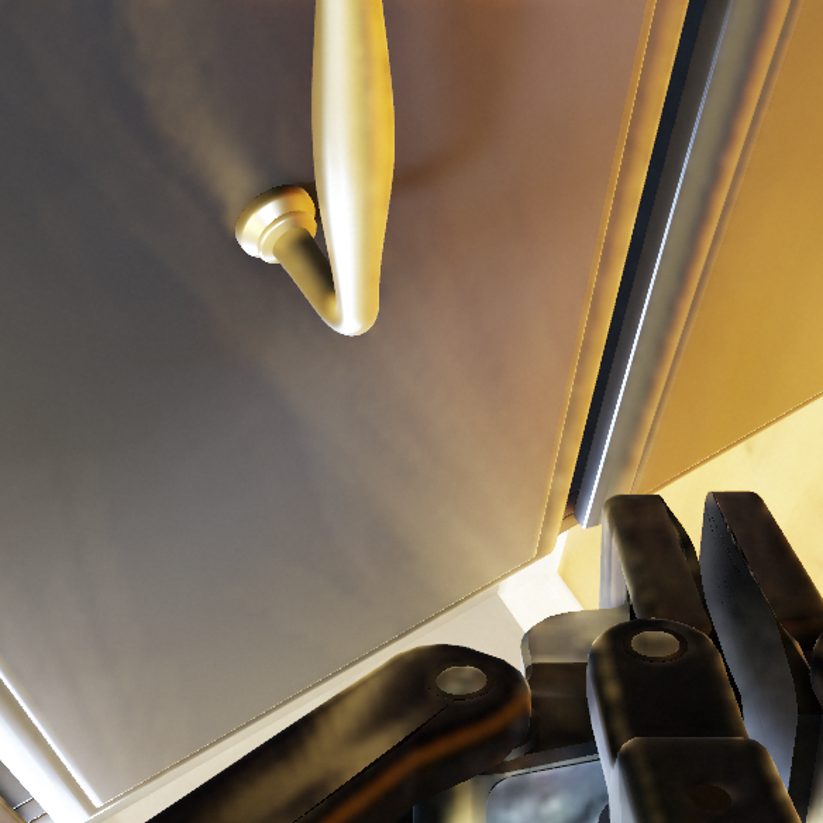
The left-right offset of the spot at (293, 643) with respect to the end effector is 0.07 m to the left.
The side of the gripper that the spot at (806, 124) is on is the right.
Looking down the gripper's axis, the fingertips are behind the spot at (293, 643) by 0.21 m.
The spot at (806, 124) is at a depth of 0.33 m.
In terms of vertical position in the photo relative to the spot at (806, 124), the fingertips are further down.
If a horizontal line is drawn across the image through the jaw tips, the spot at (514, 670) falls below it.
